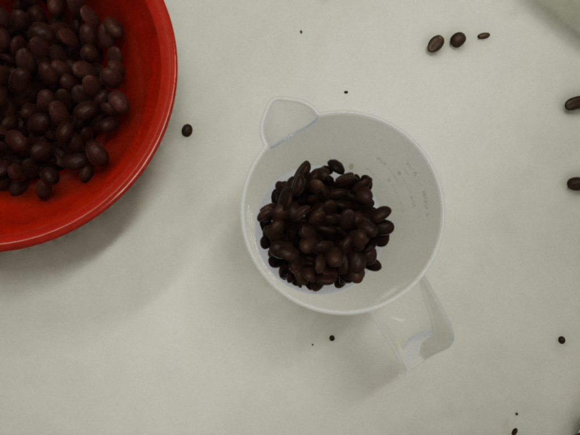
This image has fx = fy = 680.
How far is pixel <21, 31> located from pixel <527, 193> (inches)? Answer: 10.8 in
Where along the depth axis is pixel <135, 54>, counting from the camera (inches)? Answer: 13.3 in
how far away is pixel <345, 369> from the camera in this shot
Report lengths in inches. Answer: 13.8 in
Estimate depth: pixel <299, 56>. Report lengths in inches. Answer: 14.5 in
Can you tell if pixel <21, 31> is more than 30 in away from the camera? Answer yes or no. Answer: no
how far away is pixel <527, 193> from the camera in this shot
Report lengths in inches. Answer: 14.6 in
